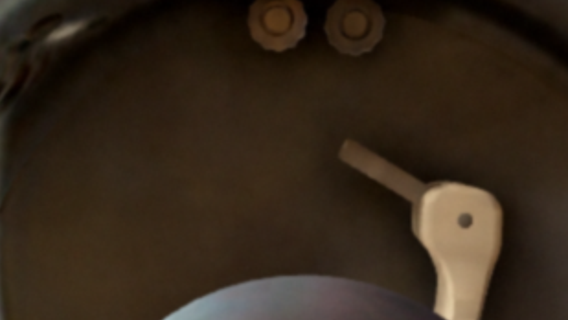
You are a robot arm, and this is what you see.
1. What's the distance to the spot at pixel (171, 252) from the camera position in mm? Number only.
148
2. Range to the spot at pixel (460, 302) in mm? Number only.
132
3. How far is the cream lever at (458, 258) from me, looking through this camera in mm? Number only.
132
